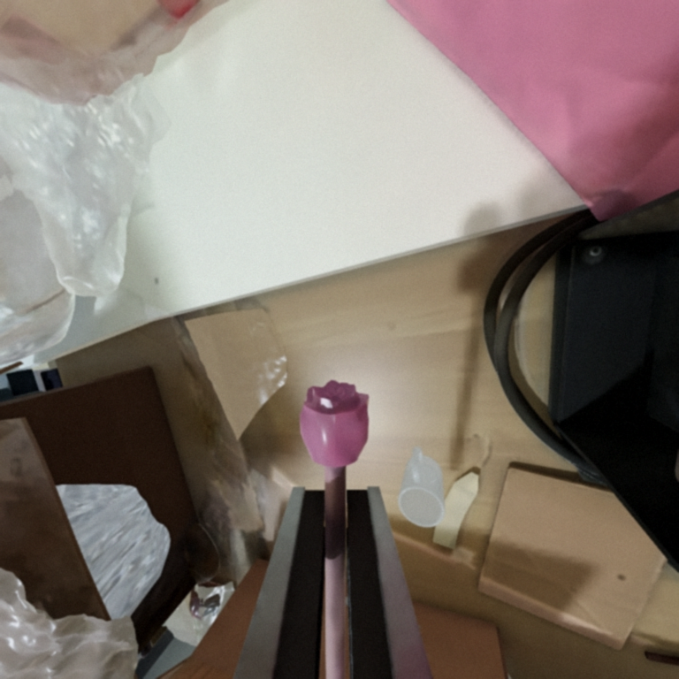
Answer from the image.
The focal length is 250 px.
the cream strip seen at (460,502) left or right of hand:
right
end effector to the cream strip seen at (460,502) axial (centimetres):
11.5
